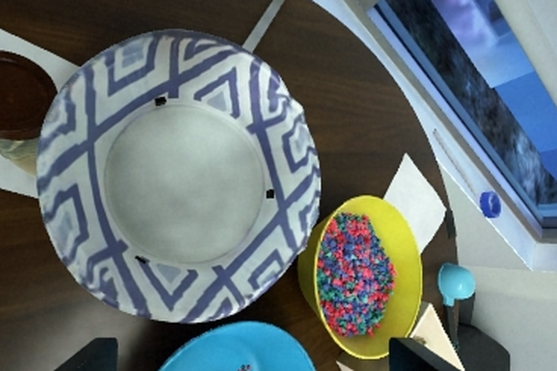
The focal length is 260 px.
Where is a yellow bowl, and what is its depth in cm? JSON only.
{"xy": [404, 312], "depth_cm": 31.5}
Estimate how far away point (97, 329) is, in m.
0.22
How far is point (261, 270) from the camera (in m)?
0.16
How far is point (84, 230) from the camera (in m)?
0.12
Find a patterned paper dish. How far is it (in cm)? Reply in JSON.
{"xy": [209, 211], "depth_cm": 17.2}
